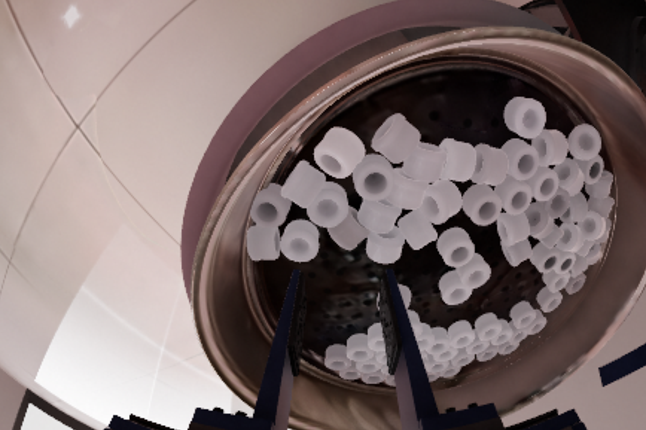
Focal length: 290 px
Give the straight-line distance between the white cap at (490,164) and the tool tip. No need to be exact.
approx. 4 in
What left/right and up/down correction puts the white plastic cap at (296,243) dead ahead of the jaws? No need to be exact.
left by 1 in; up by 0 in
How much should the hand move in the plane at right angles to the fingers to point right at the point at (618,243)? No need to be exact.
right by 9 in; up by 0 in
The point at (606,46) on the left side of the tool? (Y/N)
N
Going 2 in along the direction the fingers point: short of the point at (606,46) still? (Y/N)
Y
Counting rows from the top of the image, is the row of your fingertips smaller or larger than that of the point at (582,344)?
smaller
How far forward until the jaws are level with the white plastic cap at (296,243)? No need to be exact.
approx. 1 in
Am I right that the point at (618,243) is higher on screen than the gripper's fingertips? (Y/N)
Y
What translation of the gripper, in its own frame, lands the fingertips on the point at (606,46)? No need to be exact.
right by 9 in; up by 7 in; forward by 3 in
